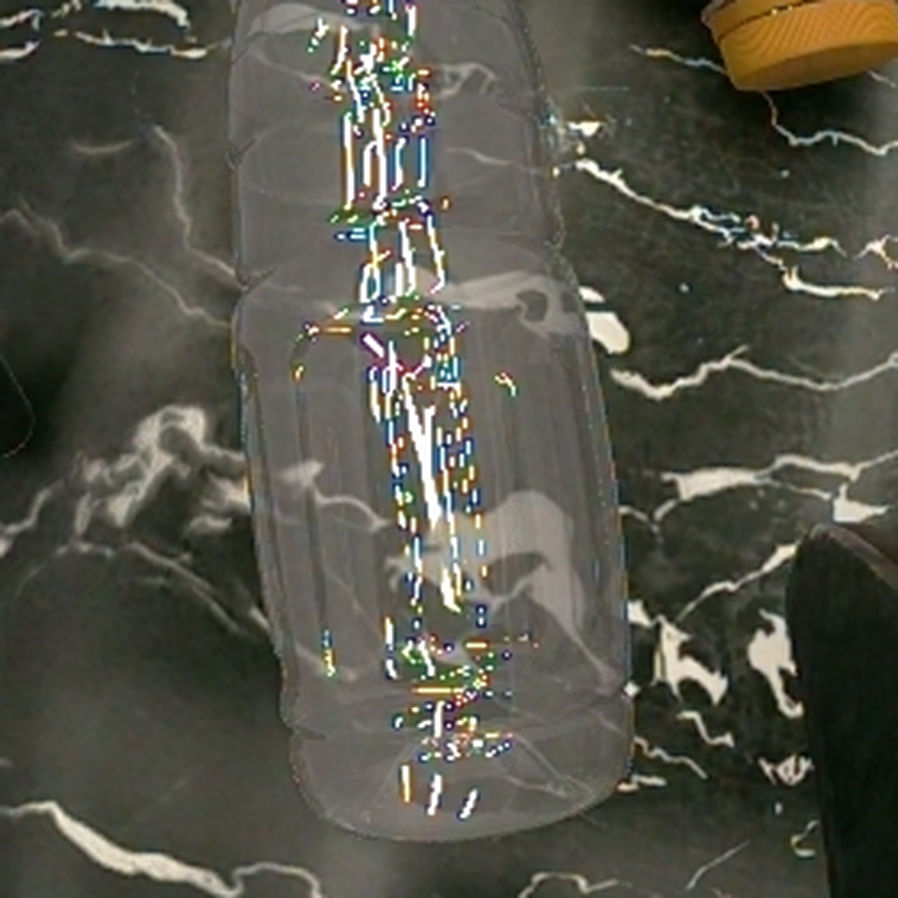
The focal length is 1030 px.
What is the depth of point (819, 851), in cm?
21.2
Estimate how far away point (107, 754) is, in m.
0.23
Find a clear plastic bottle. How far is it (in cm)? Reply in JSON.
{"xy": [468, 516], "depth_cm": 15.2}
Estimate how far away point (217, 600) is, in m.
0.22
